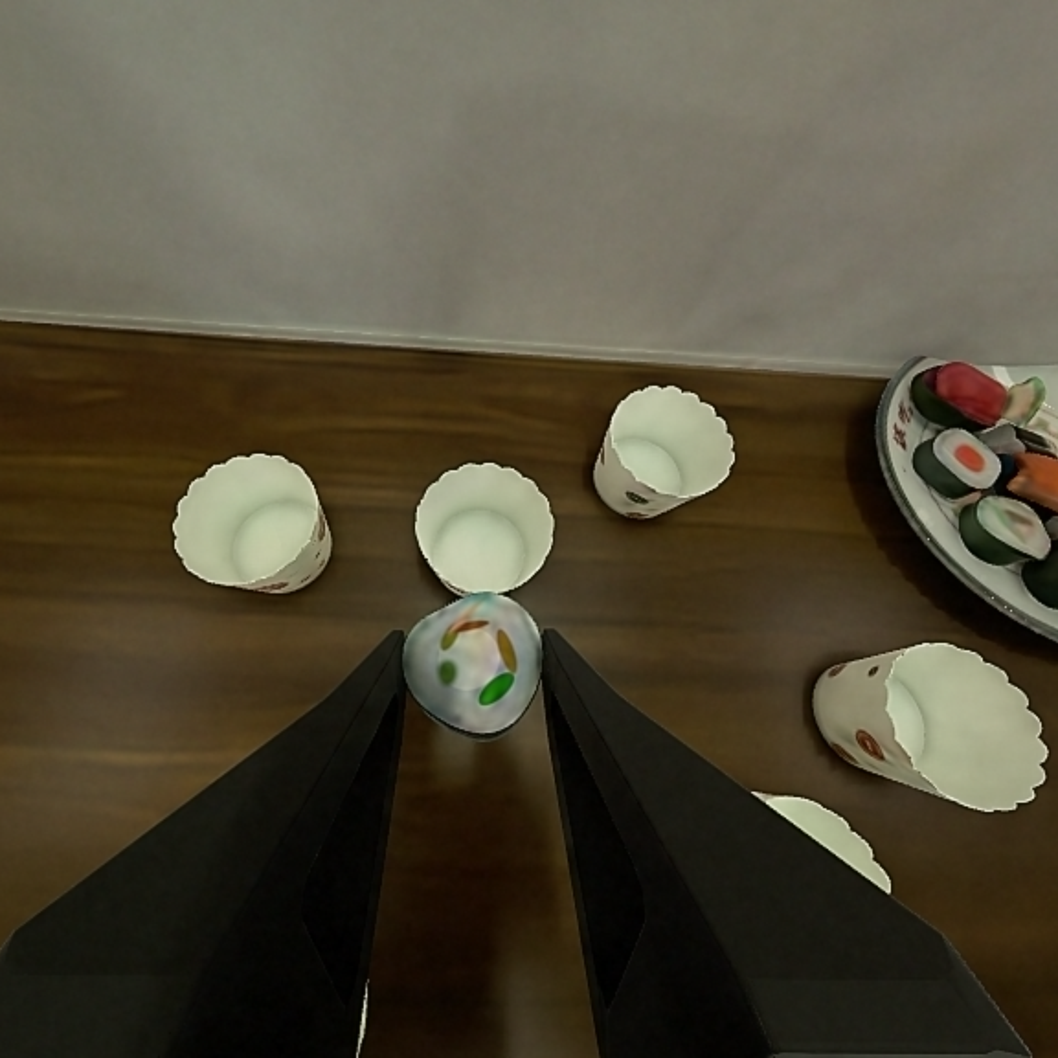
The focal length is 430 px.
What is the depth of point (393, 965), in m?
0.169
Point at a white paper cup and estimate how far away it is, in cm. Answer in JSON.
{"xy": [961, 739], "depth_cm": 18.8}
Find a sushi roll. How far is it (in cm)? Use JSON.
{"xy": [485, 665], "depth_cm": 10.4}
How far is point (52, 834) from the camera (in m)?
0.180
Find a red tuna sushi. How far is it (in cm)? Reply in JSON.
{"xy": [979, 405], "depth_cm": 23.5}
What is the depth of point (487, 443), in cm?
25.2
